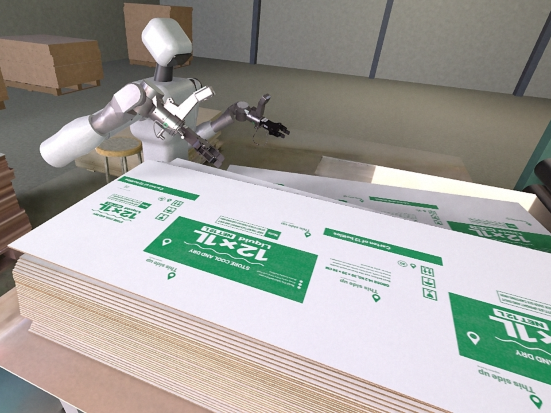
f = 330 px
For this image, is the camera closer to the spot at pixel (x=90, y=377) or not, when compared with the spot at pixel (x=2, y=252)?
Yes
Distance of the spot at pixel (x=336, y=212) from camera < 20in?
No
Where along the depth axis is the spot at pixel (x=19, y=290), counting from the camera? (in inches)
Roughly 29.8in
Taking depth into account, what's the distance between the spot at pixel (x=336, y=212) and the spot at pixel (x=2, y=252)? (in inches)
Roughly 81.3in
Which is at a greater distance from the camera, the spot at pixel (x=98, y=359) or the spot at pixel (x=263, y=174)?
The spot at pixel (x=263, y=174)
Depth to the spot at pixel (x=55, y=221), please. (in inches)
Roughly 32.9in
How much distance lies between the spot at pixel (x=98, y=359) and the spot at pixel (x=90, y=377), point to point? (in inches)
Roughly 1.6in
